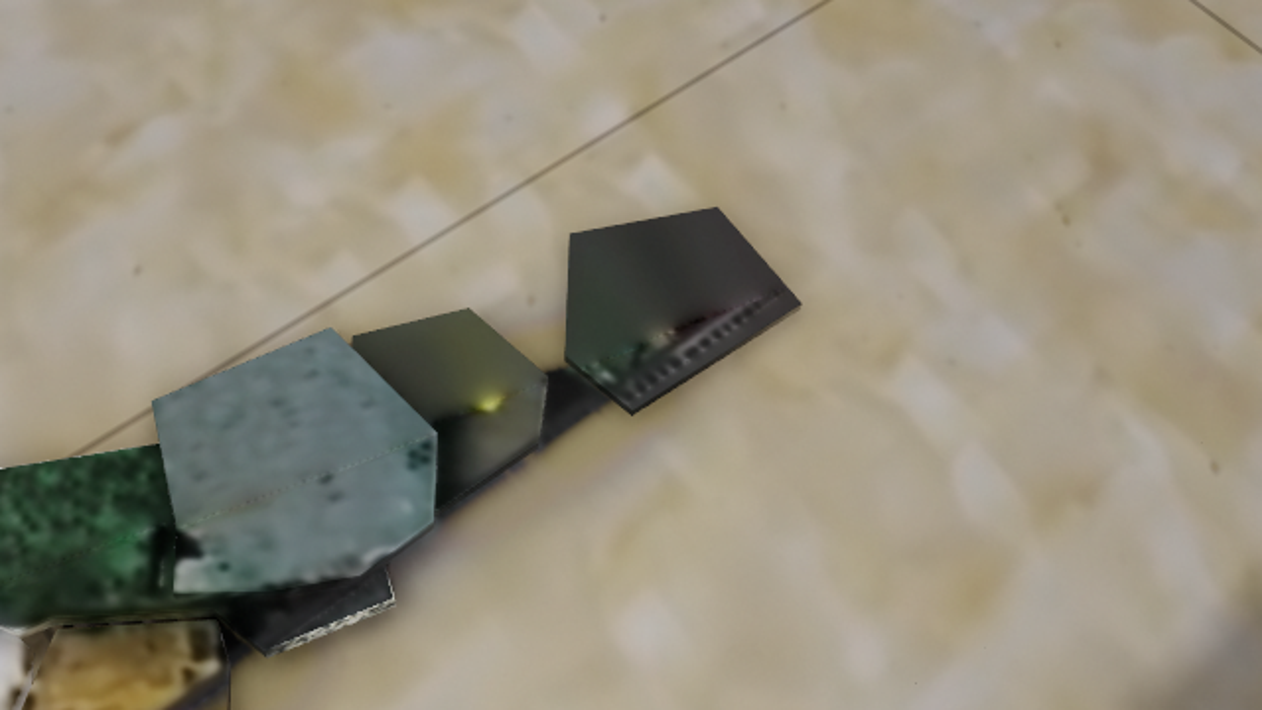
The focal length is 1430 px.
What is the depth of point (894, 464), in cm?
47.4
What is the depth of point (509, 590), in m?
0.441
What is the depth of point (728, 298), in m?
0.498
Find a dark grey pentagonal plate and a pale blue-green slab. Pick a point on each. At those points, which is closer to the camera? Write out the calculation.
Dark grey pentagonal plate: at (631, 288), depth ≈ 49.8 cm
Pale blue-green slab: at (312, 490), depth ≈ 44.0 cm
Comparison: 44.0 < 49.8
Answer: pale blue-green slab
